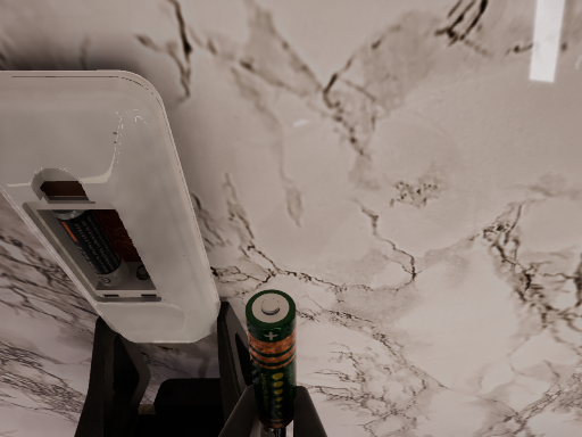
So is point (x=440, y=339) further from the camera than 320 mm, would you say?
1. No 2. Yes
1
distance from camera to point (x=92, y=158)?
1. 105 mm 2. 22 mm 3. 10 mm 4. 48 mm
1
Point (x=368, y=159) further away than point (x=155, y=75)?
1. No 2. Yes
2
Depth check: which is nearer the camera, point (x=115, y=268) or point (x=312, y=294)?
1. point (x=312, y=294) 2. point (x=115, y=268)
2
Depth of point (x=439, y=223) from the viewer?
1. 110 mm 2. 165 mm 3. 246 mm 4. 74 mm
2
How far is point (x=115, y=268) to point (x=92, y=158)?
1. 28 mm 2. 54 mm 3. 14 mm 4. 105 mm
2
